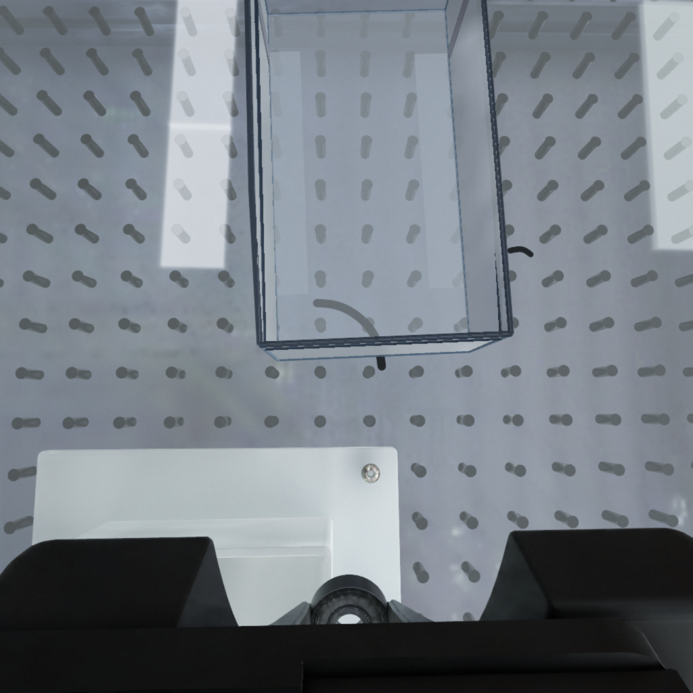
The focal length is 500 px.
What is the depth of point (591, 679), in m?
0.038
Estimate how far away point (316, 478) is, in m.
0.242
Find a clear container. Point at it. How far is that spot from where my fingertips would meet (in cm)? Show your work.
Where the fingertips would meet: pixel (344, 613), depth ≈ 15.0 cm
Clear container: pixel (388, 210), depth ≈ 26.2 cm
Ahead = object depth - fingertip depth = 26.2 - 15.0 = 11.2 cm
Right of the fingertips ≈ 2.3 cm
Down from the fingertips ≈ -15.2 cm
Total distance = √(ahead² + right² + down²) = √(11.2² + 2.3² + (-15.2)²) = 19.0 cm
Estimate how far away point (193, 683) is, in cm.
3.6
